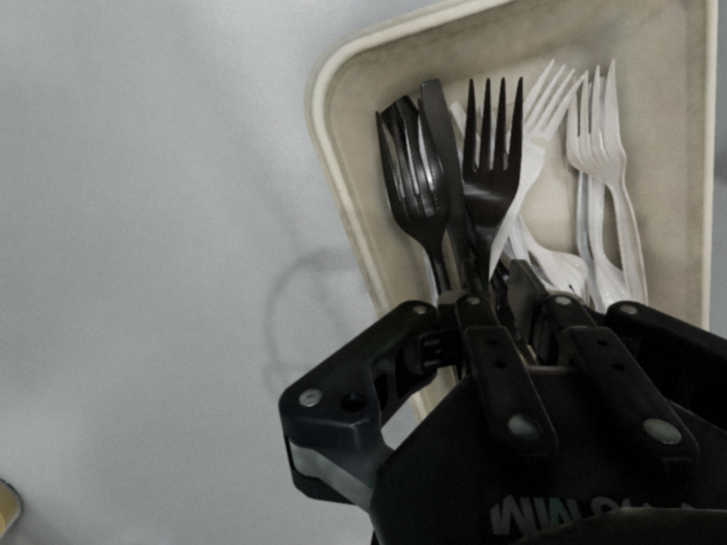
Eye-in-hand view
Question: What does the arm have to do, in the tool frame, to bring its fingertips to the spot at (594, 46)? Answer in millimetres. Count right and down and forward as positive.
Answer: +43, -98, +39

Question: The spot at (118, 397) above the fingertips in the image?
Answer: no

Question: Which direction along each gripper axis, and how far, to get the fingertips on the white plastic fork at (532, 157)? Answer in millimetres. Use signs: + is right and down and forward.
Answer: +23, -50, +40

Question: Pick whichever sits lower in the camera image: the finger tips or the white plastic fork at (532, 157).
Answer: the finger tips

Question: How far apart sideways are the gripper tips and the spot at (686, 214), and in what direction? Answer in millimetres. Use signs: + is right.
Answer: +84

